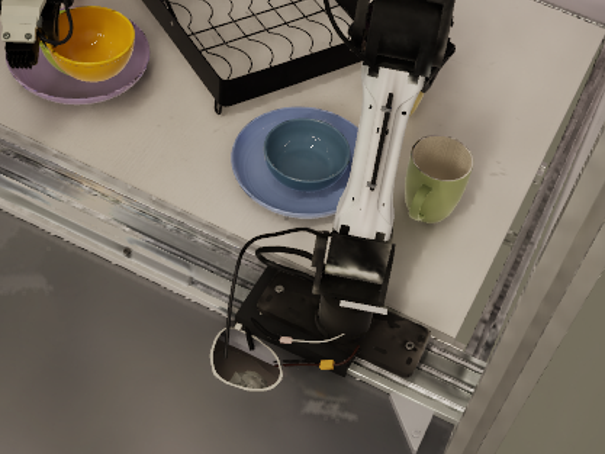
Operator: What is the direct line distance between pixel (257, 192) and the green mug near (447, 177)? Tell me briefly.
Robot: Somewhere around 0.26 metres.
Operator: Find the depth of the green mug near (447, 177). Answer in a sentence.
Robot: The camera is 1.26 metres from the green mug near (447, 177).
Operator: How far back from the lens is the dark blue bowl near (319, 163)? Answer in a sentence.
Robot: It's 1.29 metres away.
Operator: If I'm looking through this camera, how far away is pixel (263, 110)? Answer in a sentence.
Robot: It's roughly 1.36 metres from the lens.
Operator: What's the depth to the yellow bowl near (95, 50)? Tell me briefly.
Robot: Estimated at 1.27 metres.
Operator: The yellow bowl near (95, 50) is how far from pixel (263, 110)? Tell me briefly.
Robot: About 0.25 metres apart.
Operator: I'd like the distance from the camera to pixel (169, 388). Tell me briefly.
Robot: Close to 1.07 metres.
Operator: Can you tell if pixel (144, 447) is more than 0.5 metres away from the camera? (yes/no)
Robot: Yes
